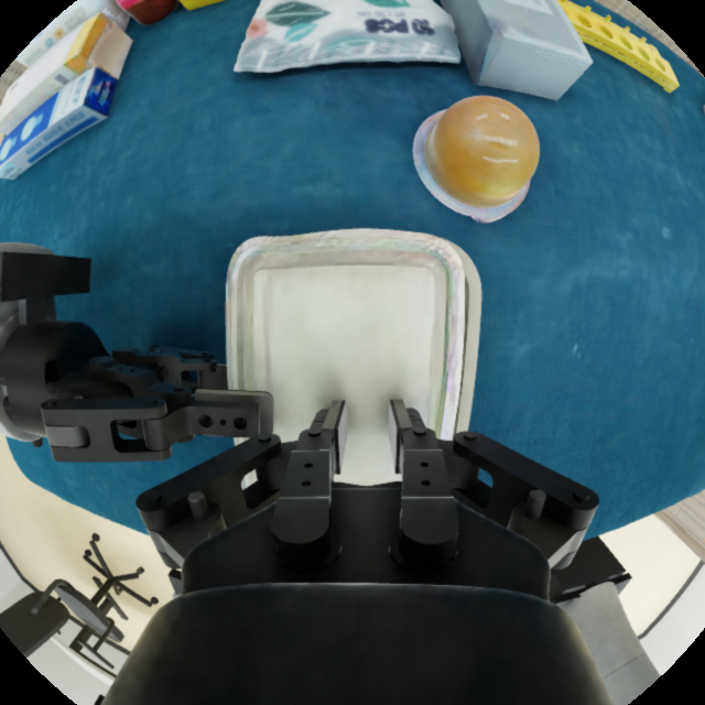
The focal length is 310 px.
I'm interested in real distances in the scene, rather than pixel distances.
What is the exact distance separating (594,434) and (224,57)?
47.3cm

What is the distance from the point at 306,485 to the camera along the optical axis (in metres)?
0.075

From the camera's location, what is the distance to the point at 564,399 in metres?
0.207

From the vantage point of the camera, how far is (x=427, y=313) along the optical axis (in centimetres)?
14.7

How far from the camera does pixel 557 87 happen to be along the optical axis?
14.1cm

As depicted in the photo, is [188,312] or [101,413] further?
[188,312]

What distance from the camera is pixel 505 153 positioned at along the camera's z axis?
0.129m

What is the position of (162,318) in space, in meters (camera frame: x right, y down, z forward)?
(-0.150, -0.027, 0.211)

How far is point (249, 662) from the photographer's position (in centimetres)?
1.5

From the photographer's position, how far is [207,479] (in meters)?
0.081

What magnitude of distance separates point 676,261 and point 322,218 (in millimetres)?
346

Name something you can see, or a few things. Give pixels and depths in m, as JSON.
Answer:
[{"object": "orange dome", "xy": [499, 159], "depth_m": 0.133}]

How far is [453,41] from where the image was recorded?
5.58 inches

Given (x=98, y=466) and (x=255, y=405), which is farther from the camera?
(x=98, y=466)

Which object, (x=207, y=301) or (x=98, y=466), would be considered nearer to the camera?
(x=207, y=301)

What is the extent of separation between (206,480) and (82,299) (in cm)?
26.8

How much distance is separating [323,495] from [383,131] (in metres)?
0.221

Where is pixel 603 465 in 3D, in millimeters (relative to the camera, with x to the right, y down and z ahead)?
(245, 111, 217)
